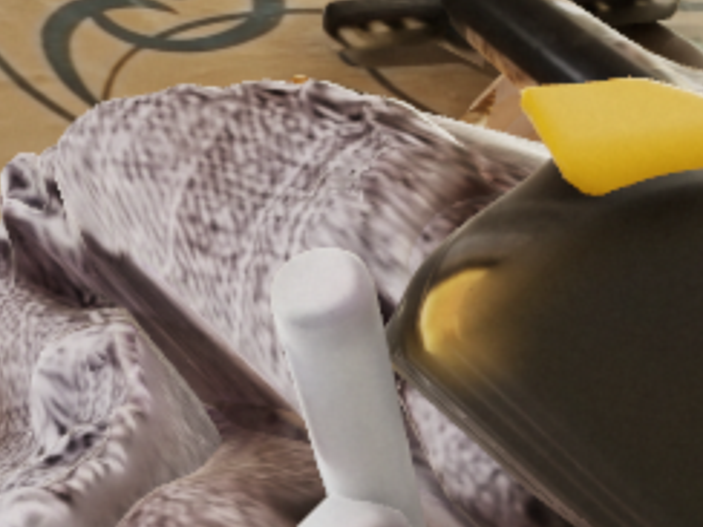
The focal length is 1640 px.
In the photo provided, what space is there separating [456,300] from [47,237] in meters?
0.186

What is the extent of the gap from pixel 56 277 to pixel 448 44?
13.82 inches

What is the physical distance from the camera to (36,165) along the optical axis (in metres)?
0.460

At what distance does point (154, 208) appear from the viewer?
1.334 feet

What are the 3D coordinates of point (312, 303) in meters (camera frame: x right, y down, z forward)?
(-0.007, 0.007, 0.290)

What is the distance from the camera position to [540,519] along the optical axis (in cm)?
34.7

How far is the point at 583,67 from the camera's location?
0.653 m

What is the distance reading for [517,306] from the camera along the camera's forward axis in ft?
0.911

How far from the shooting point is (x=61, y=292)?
1.450 feet

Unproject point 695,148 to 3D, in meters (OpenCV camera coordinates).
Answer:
(0.059, -0.020, 0.305)

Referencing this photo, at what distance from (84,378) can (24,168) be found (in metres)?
0.085

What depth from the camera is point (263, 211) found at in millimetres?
394

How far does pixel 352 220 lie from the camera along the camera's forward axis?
38.2 cm

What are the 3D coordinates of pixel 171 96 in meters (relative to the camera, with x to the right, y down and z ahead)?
(-0.045, -0.042, 0.415)

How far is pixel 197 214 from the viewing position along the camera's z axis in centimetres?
40.1
